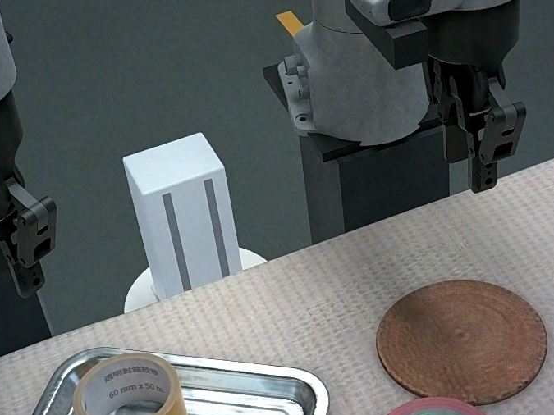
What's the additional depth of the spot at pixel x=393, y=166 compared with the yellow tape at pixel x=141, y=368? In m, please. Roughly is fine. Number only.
0.3
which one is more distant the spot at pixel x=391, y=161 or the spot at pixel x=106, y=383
spot at pixel x=391, y=161
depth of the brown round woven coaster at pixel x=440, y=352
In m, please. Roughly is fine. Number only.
1.0
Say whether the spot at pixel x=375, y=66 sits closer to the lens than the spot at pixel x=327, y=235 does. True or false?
true
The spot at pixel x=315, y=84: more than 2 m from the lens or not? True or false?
false
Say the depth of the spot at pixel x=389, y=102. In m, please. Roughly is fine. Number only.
1.2
